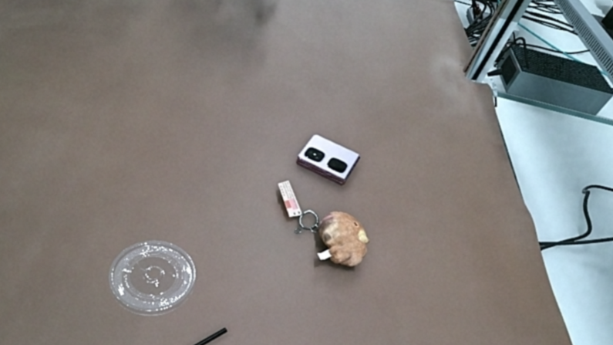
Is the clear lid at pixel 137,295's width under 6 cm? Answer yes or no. no
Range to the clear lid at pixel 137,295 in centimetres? approximately 51.1 cm
